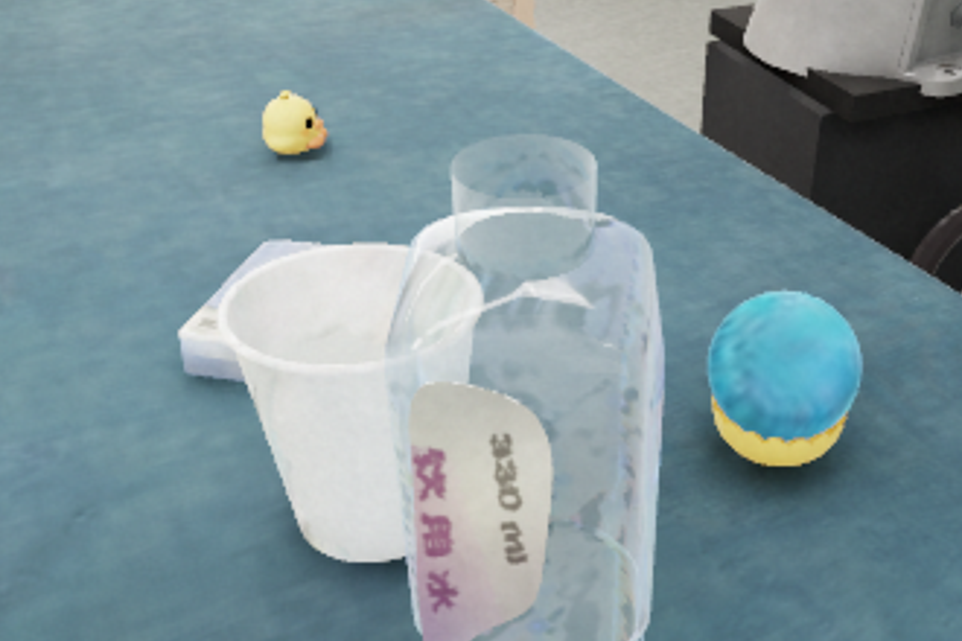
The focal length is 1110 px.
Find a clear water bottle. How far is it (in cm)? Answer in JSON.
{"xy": [505, 616], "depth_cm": 20.9}
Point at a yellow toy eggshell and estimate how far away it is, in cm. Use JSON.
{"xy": [741, 441], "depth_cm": 37.3}
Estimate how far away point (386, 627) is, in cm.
32.6
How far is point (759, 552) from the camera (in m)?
0.35
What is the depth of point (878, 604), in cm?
33.2
